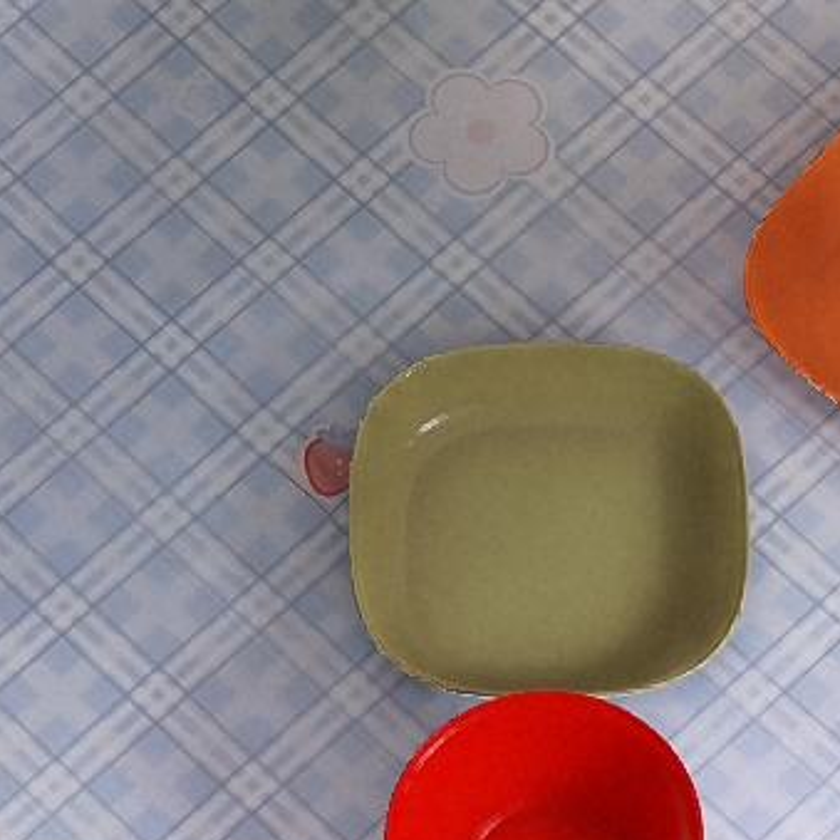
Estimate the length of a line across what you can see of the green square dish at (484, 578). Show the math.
Actual span ≈ 14.6 cm
Edges: (349, 520), (750, 520)
Span in pixels = 750 - 349 = 401 px
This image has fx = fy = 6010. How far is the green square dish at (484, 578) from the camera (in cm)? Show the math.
Distance = focal length × actual span / span in pixels = 6010 × 14.6 / 401 = 218.8 cm
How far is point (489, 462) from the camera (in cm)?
223.3
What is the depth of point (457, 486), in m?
2.230
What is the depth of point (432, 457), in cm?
223.6
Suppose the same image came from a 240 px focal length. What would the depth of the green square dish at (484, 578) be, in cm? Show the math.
Distance = focal length × actual span / span in pixels = 240 × 14.6 / 401 = 8.7 cm
